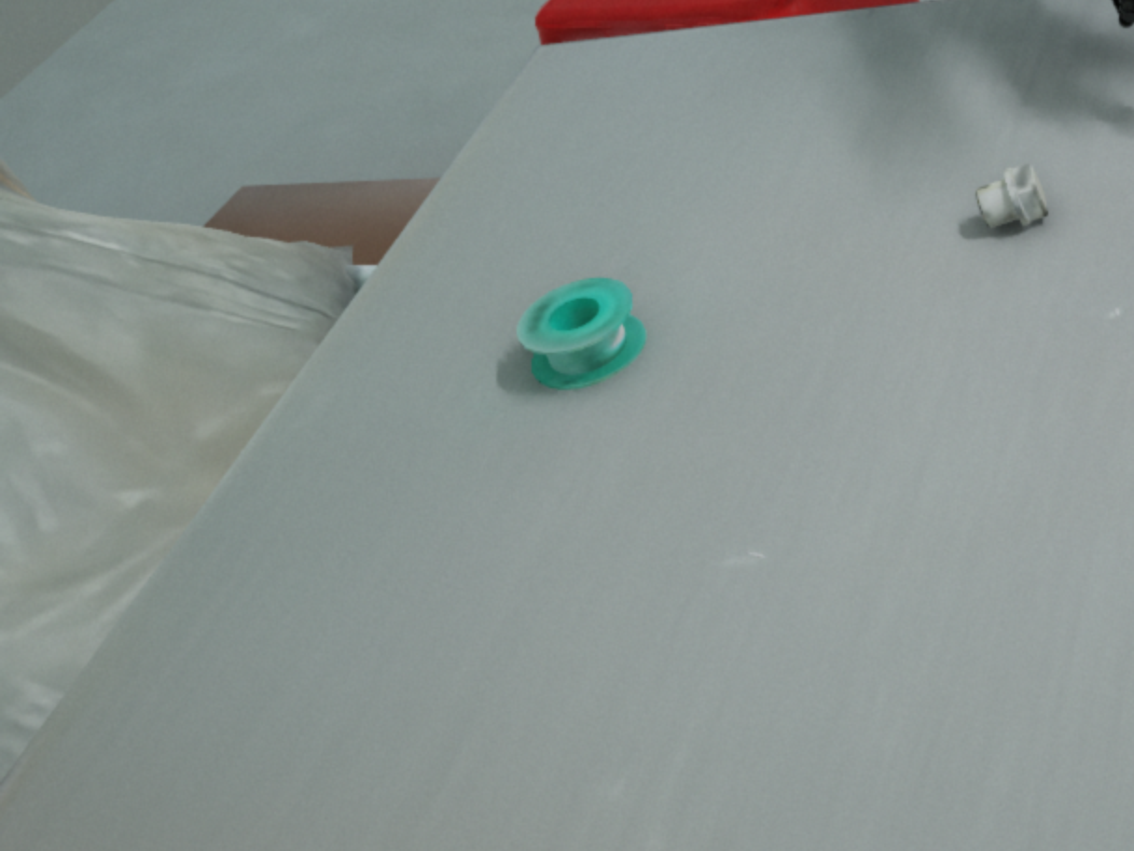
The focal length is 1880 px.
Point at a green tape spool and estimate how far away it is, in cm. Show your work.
Position in the image: (592, 344)
Opposite edges: (531, 352), (630, 315)
Size in pixels = sqrt((630 - 531)**2 + (352 - 315)**2) = 106 px
Actual size ~ 4.9 cm
Distance from the camera = focal length * actual size / size in pixels = 1880 * 4.9 / 106 = 86.9 cm
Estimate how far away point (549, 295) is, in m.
0.91
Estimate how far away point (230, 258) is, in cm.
132.4
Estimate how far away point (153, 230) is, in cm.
132.9
